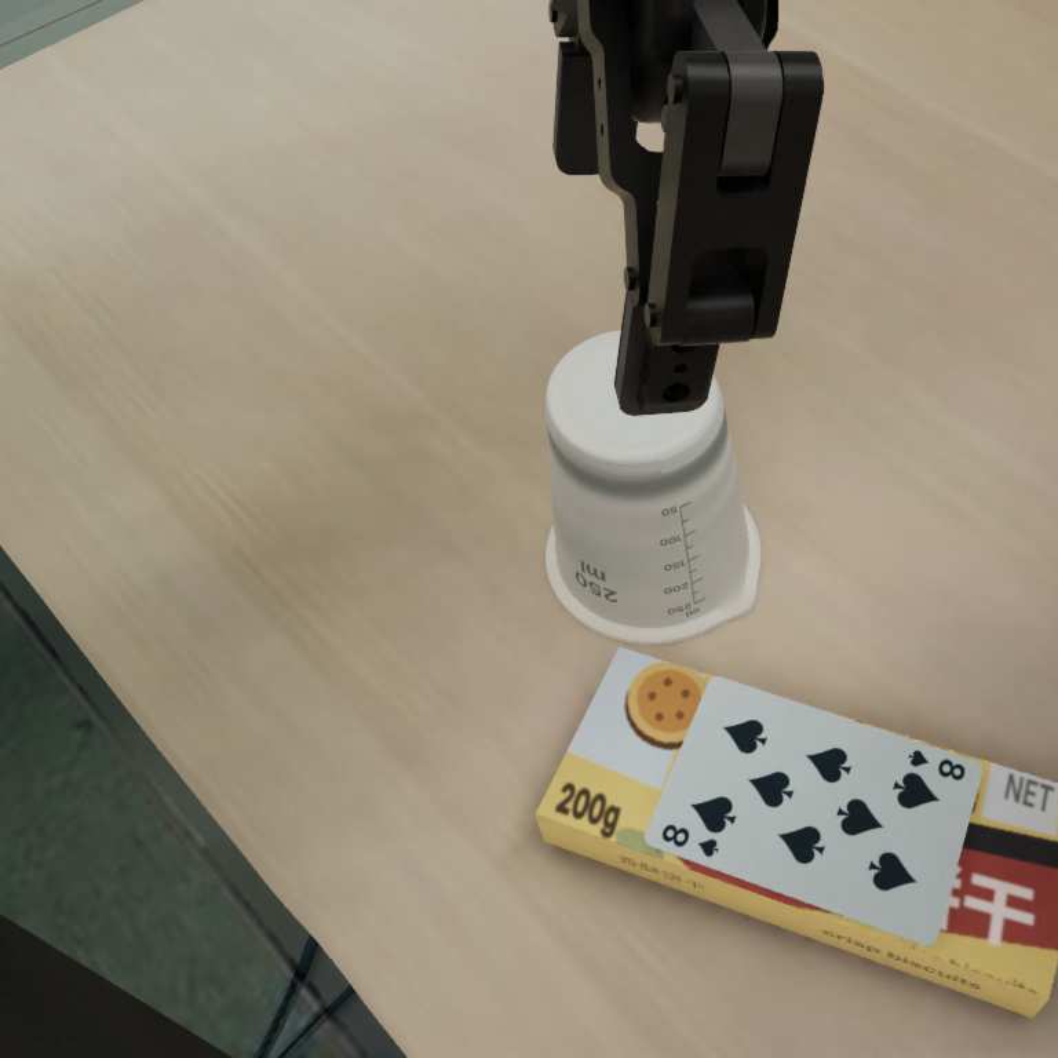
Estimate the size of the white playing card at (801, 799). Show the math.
Actual size ≈ 8.6 cm
Edges: (678, 755), (959, 856)
Size in pixels = √((959 - 678)² + (856 - 755)²) = 299 px
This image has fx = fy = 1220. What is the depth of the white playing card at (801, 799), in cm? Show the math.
Distance from the camera = focal length × actual size / size in pixels = 1220 × 8.6 / 299 = 35.1 cm
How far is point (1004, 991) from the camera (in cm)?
33.1
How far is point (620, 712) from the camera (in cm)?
37.2
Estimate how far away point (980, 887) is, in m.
0.34
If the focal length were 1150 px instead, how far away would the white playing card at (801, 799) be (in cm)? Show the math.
Distance from the camera = focal length × actual size / size in pixels = 1150 × 8.6 / 299 = 33.1 cm
